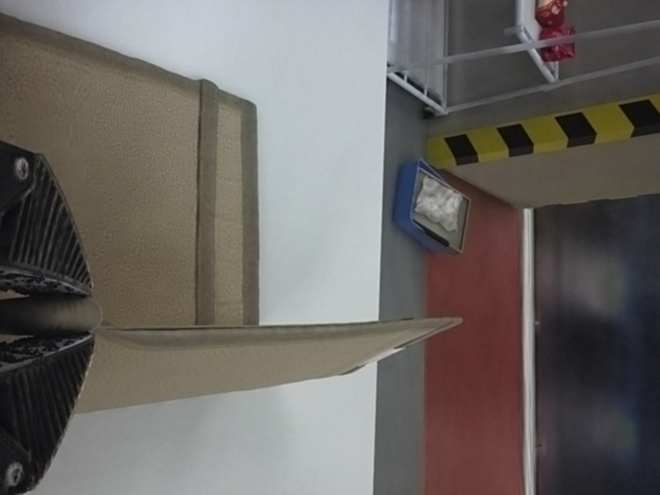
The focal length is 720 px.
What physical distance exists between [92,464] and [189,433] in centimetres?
7.0

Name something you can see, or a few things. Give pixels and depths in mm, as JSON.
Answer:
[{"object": "rack", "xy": [420, 63], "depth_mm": 1992}, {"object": "blue bin", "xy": [411, 202], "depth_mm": 2165}]

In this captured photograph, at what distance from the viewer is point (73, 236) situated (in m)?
0.183

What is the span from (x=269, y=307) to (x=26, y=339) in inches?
13.13

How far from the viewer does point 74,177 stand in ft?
1.276

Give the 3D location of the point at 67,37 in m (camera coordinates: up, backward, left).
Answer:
(0.115, -0.392, 0.143)

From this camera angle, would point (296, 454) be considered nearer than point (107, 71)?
No

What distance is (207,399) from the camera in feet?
1.515

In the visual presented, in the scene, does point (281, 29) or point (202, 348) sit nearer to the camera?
point (202, 348)

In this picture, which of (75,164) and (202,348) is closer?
(202,348)

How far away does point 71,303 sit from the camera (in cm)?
18.7

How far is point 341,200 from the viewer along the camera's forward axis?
59.4cm

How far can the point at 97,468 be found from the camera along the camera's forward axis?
394mm

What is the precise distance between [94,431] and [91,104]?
0.181 meters

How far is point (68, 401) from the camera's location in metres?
0.171

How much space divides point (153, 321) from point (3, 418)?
0.925 feet

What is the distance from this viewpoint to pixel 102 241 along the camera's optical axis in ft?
1.315

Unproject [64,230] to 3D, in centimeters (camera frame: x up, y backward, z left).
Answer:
(0.4, -17.4, 6.4)
